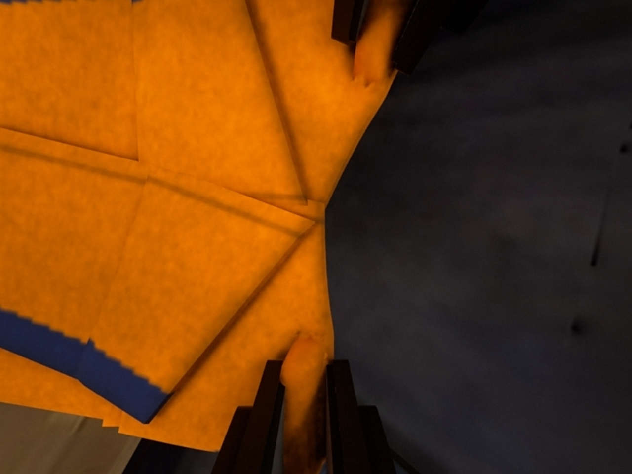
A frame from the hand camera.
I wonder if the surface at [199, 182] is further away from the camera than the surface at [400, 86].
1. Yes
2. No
2.
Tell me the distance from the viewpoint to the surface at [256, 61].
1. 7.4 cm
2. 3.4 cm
1.
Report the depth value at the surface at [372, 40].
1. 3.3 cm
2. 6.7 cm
2.
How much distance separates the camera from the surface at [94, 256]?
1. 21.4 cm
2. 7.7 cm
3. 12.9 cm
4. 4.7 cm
2.
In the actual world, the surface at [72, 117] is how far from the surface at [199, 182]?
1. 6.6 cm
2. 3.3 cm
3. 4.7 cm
3.
